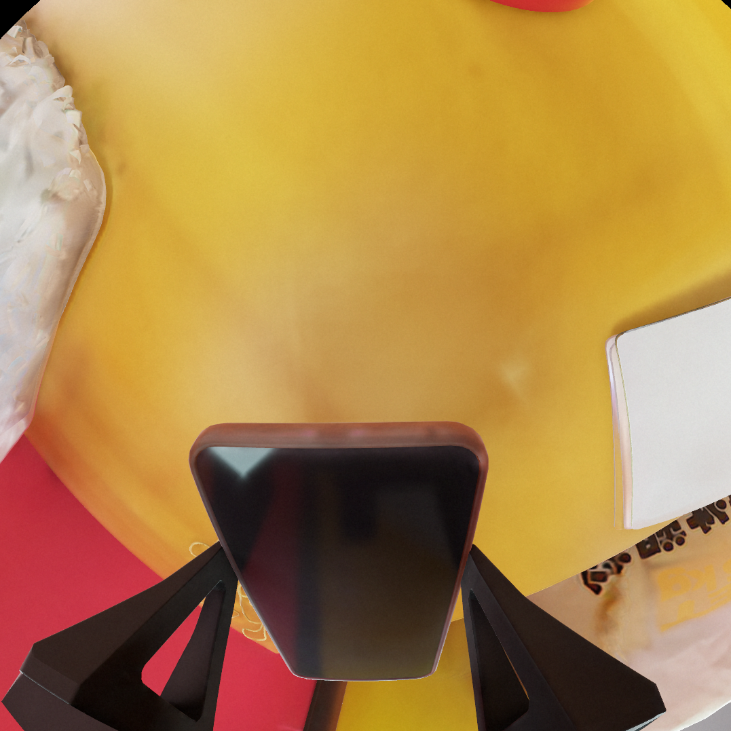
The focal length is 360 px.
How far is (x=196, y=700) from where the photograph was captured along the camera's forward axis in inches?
2.46

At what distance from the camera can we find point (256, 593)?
4.19 inches

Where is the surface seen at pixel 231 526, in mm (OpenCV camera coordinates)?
(-40, 46, 91)

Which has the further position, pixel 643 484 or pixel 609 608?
pixel 609 608

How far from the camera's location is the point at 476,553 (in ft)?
0.30

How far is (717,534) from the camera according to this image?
17.8 centimetres

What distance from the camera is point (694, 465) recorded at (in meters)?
0.12

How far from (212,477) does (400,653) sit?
0.12 metres

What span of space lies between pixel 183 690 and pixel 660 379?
0.20m

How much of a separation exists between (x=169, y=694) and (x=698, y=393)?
0.747ft

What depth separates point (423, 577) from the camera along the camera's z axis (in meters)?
0.10

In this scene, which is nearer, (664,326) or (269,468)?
(269,468)

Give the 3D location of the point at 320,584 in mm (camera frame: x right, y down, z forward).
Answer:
(-16, 72, 102)

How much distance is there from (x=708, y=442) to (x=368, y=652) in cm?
19.2

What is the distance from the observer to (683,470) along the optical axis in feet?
0.40

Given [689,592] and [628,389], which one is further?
[689,592]

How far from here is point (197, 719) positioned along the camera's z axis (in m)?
0.06
